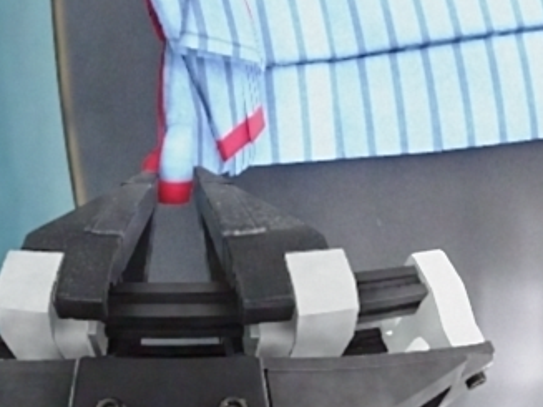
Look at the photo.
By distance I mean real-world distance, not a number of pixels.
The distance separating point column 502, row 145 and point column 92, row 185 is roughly 452 mm.
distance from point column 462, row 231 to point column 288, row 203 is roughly 154 mm
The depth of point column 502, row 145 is 256 mm.
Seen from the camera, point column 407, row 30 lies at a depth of 258 mm.
